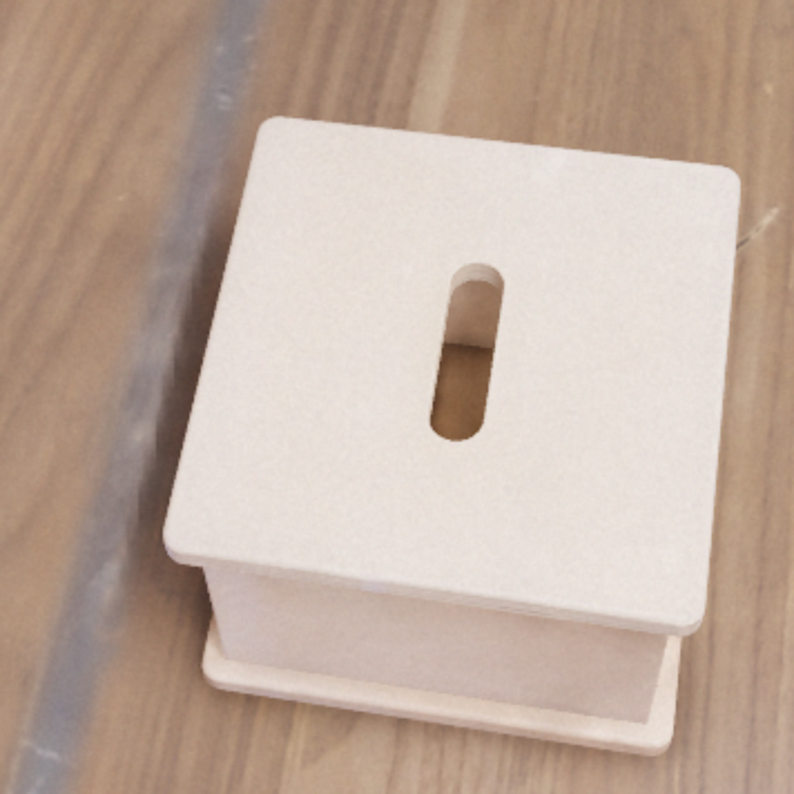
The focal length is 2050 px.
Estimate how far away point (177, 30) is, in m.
0.805
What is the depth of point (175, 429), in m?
0.710
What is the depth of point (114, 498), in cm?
69.7
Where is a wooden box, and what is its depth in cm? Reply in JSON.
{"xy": [402, 534], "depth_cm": 56.2}
